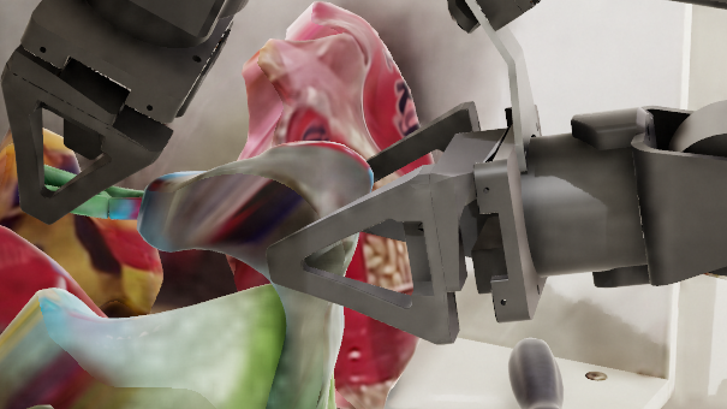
How long would a straight line from the surface at x=173, y=75 to the dark handled screwdriver at pixel x=529, y=392 be (millimetres)? Approx. 320 mm
Give the depth of the dark handled screwdriver at pixel x=529, y=392 relative to the camera. Use millimetres. Approx. 993 mm
I'd like the distance from the camera to the surface at x=195, y=110. Use millimetres. Approx. 1154 mm
Find the distance between the surface at x=75, y=381 and the camera. Use millimetres. Approx. 855 mm
How far is the surface at x=625, y=320 to the surface at x=647, y=357 (millimetres)? Approx. 23 mm
